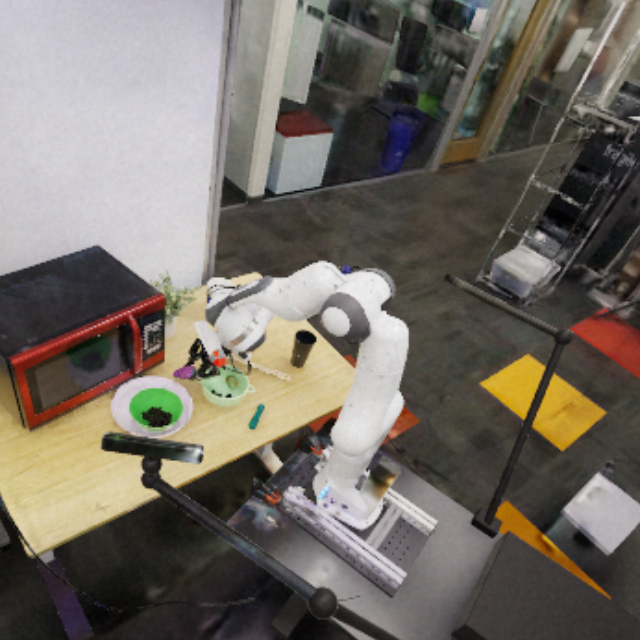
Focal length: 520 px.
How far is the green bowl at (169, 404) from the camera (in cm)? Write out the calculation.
Actual size: about 15.8 cm
Edge pixels: (129, 410), (183, 410)
Apparent size = 183 - 129 = 54 px
Depth = focal length * actual size / apparent size = 520 * 15.8 / 54 = 152.1 cm
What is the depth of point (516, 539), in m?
1.543
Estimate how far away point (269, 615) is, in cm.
208.1
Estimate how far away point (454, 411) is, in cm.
310.0
